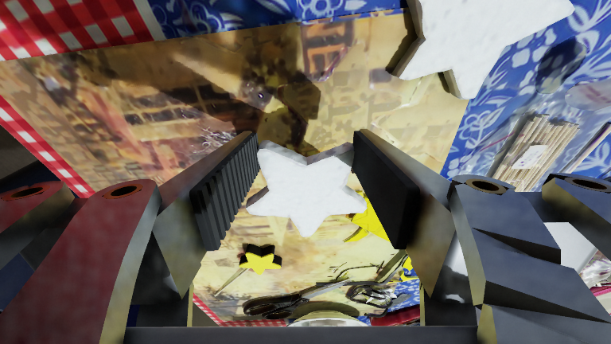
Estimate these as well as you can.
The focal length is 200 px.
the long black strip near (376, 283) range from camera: 30 cm
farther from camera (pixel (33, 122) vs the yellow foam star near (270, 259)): The yellow foam star near (270, 259)
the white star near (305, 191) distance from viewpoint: 12 cm
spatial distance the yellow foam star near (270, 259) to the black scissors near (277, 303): 14 cm
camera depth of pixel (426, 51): 11 cm
